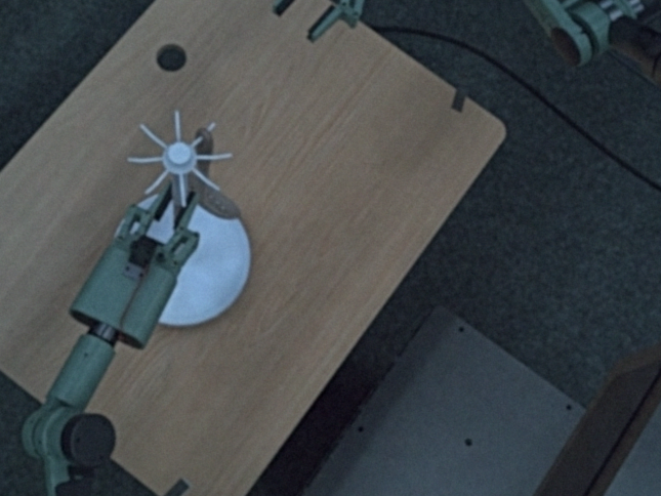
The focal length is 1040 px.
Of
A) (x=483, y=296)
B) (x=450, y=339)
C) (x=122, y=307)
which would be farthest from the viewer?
(x=483, y=296)

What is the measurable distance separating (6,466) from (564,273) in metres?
1.241

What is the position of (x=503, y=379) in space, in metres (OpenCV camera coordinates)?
(0.303, 0.230, 1.857)

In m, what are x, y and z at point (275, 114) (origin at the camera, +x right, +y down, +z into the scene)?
(-0.089, -0.216, 1.678)

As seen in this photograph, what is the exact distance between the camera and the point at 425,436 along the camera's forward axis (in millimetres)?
1816

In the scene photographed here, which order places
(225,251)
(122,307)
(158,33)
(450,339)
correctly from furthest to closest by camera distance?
1. (450,339)
2. (158,33)
3. (225,251)
4. (122,307)

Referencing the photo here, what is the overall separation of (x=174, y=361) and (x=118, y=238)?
355 millimetres

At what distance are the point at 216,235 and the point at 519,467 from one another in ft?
2.225

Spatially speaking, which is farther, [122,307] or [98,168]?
[98,168]

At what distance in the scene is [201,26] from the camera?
1702 mm

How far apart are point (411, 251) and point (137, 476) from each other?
21.07 inches

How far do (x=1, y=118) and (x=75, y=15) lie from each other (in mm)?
293

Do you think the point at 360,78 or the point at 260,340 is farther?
the point at 360,78

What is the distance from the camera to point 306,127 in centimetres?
167.8

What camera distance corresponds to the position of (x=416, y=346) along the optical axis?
6.082 feet

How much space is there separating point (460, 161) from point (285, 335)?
405mm

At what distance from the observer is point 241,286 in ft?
5.121

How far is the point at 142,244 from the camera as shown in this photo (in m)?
1.215

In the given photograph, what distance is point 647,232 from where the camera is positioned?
7.755 feet

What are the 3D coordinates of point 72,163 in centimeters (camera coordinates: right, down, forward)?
(-40.4, -13.2, 161.7)

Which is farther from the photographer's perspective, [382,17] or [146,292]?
[382,17]

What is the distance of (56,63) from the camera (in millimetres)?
2301

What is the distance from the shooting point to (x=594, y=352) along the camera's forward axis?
2.278m
